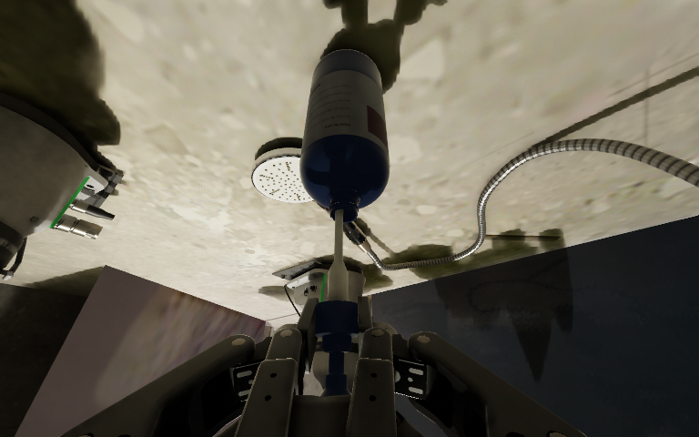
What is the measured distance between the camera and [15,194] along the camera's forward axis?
0.273 m

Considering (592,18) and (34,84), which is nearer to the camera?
(592,18)

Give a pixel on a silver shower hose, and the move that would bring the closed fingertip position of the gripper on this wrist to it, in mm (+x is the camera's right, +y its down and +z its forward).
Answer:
(690, 174), offset (299, -95, 68)

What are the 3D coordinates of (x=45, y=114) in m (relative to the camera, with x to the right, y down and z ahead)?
(-0.343, -0.117, 0.297)

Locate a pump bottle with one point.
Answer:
(354,163)

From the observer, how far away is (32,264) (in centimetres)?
71.0

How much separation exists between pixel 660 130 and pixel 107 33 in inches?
23.80

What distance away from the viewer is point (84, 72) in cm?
26.7

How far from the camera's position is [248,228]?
0.536m

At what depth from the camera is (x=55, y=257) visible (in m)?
0.666

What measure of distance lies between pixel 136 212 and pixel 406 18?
21.20 inches

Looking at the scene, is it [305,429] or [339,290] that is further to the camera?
[339,290]

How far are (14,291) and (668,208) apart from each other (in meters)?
1.717

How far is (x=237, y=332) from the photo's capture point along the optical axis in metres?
1.133

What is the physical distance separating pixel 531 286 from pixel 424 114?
1.744 feet

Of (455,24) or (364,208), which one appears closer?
(455,24)

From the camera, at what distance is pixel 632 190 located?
0.421 m

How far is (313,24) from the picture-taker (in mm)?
229

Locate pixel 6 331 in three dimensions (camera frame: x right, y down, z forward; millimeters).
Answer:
(-1067, 353, 822)
